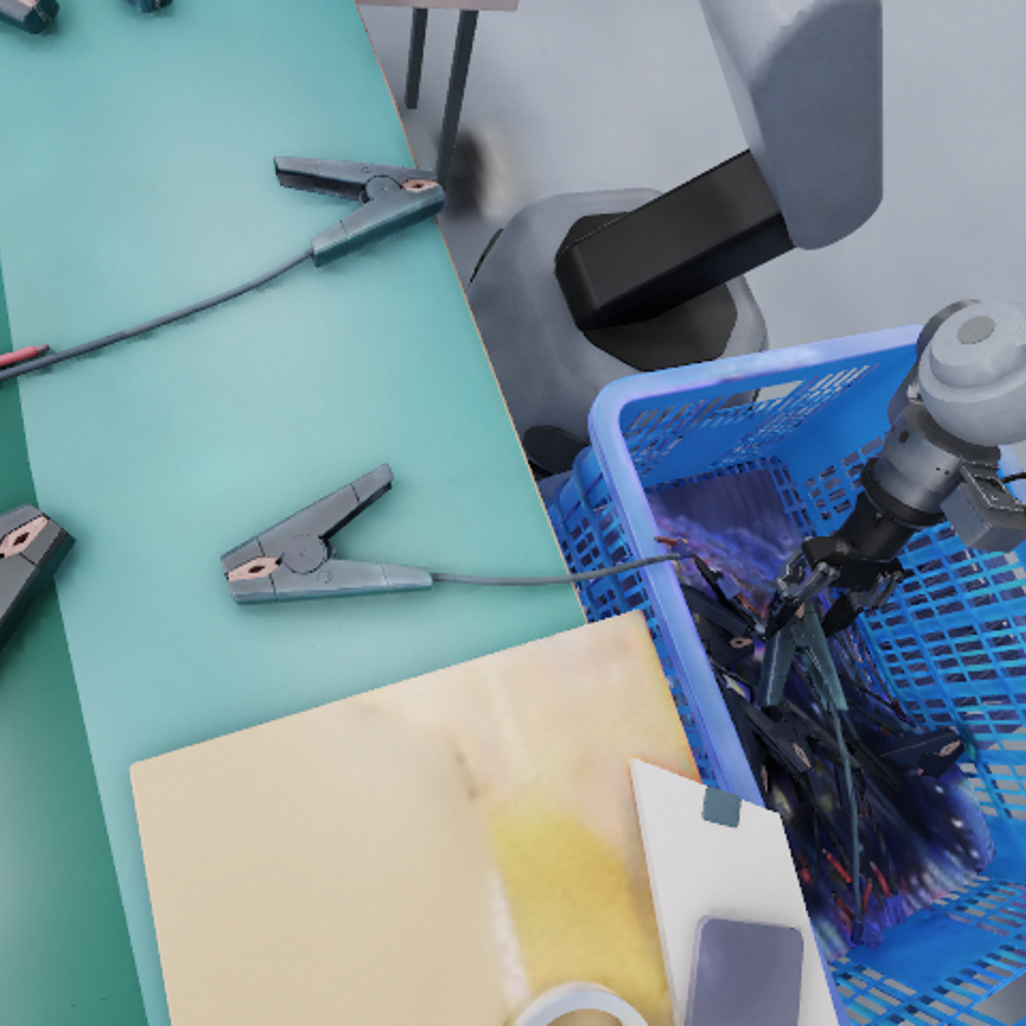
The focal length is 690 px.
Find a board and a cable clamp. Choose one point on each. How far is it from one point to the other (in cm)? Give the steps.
Board: at (281, 832), depth ≈ 37.1 cm
Cable clamp: at (364, 227), depth ≈ 51.3 cm
Gap in the image plane ≈ 38.2 cm
Depth gap = 51.3 − 37.1 = 14.2 cm
Distance = √(gap in the image plane² + depth gap²) = √(38.2² + 14.2²) = 40.8 cm
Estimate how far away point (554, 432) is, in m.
1.16
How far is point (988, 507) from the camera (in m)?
0.46
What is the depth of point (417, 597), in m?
0.46
